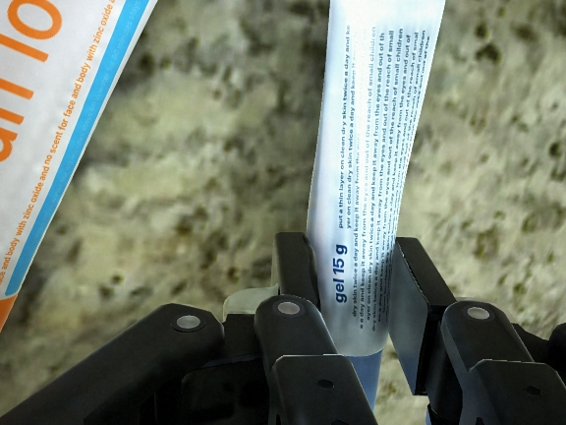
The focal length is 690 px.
From where this photo was taken, how far away is the surface at (249, 191)?
Options: 31.4 cm | 52.6 cm | 18.8 cm
18.8 cm
From where this photo was taken, how far away is the surface at (275, 17)?
Options: 17.3 cm | 9.0 cm | 2.4 cm | 4.7 cm
17.3 cm
From where this photo was taken, how far away is the surface at (16, 37)?
Options: 13.4 cm | 9.3 cm | 27.8 cm | 19.3 cm
13.4 cm
From where this photo was taken, how far away is the surface at (466, 298)?
Options: 14.7 cm | 8.2 cm
14.7 cm
From where this photo was taken, how far away is the surface at (231, 60)?
Options: 17.4 cm | 9.2 cm
17.4 cm
From where this photo was taken, how far away is the surface at (547, 181)?
Options: 43.7 cm | 21.9 cm
21.9 cm
For this image, determine the depth of the surface at (466, 242).
Options: 21.7 cm | 4.7 cm | 13.0 cm | 7.8 cm
21.7 cm
